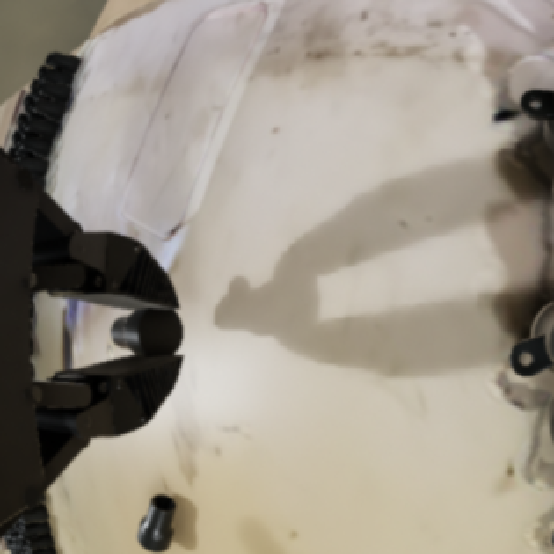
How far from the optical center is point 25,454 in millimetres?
65

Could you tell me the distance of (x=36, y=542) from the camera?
380 mm

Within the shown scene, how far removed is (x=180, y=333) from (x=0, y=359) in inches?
4.82

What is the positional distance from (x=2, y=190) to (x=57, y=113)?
1.495 ft

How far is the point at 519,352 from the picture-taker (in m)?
0.098

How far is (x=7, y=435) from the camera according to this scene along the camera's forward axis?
0.061 metres

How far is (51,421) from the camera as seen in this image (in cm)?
10.1

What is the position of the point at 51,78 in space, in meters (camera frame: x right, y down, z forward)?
(-0.297, -0.267, 0.398)

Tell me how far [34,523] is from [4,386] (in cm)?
55.0

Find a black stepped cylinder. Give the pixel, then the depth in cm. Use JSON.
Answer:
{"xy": [141, 326], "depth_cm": 16.9}

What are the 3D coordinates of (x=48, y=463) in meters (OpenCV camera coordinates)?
(-0.066, 0.050, 0.086)

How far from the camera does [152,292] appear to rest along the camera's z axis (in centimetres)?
15.6

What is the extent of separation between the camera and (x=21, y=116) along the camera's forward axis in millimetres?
445

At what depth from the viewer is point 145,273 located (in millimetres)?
152
